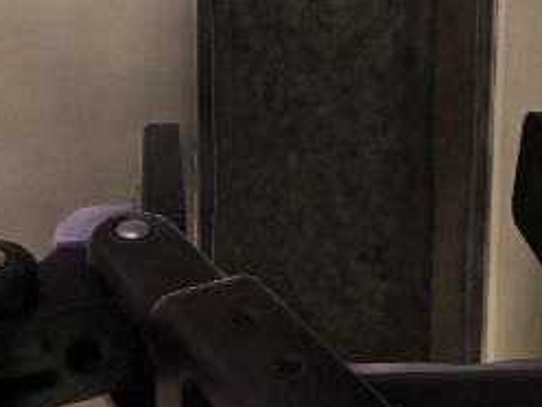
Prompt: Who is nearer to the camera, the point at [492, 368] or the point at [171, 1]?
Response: The point at [492, 368]

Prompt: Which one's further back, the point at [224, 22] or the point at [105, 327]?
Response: The point at [224, 22]

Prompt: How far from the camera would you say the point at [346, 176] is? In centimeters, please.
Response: 18cm

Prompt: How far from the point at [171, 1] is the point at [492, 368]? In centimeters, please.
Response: 12cm

